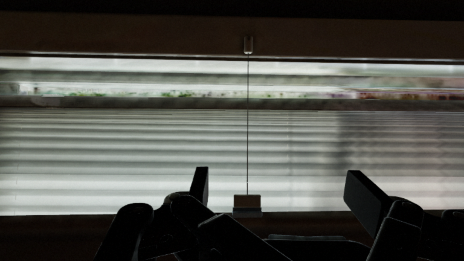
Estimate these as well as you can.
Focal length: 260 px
point <298, 156> lateral offset from the gripper axis (mm; positive means left): -89
nearest to gripper (point <263, 125> | point <257, 14>): point <263, 125>
point <298, 156> distance along gripper axis (mm): 255
